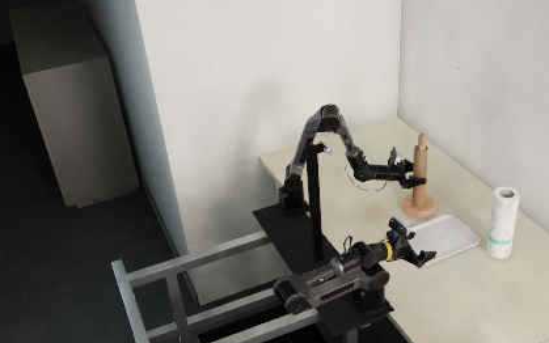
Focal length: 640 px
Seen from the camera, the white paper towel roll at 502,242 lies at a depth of 2.12 meters.
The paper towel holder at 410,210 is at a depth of 2.40 meters.
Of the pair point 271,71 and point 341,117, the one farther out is point 271,71.
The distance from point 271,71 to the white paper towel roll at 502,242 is 1.16 meters.
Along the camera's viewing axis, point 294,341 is 2.35 meters out.
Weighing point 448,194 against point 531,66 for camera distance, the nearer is point 531,66.
